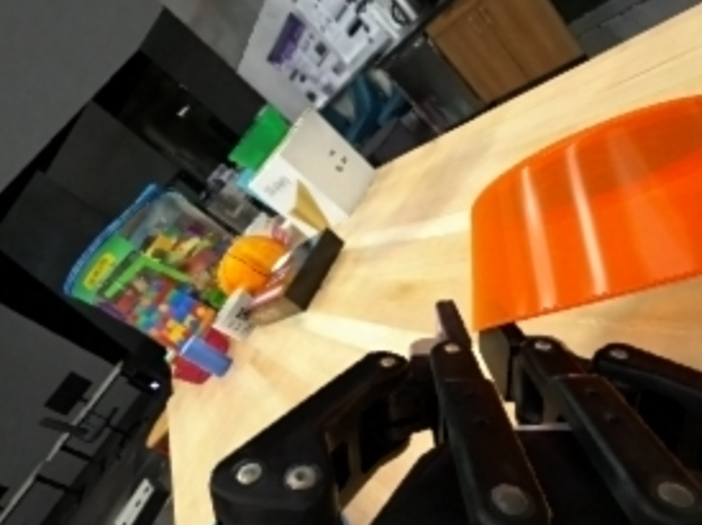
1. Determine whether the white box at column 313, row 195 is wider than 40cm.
no
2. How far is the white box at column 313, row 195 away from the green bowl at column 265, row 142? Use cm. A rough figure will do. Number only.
12
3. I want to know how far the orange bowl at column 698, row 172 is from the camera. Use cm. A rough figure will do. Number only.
11
